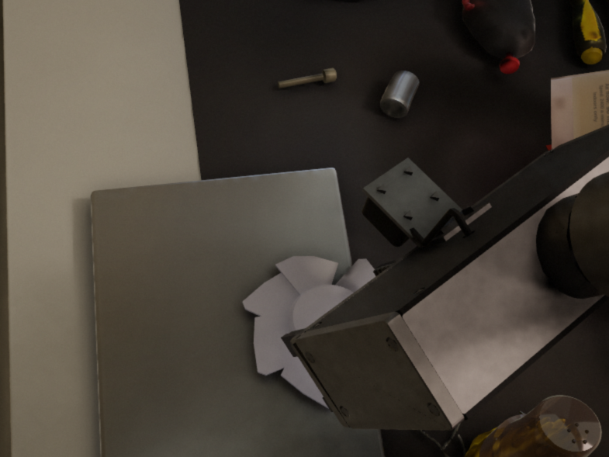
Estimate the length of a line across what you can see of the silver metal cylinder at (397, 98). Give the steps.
Physical size ≈ 3.2 cm
Opposite edges: (389, 115), (411, 72)
Size in the image = sqrt((411 - 389)^2 + (115 - 72)^2) = 48 px
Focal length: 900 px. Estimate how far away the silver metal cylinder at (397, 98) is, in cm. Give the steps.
Distance = focal length * physical size / size in the image = 900 * 3.2 / 48 = 60.0 cm
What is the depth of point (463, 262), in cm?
29.9
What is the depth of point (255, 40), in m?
0.632
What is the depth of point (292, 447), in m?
0.474
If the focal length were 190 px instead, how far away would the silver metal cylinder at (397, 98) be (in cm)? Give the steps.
Distance = focal length * physical size / size in the image = 190 * 3.2 / 48 = 12.7 cm
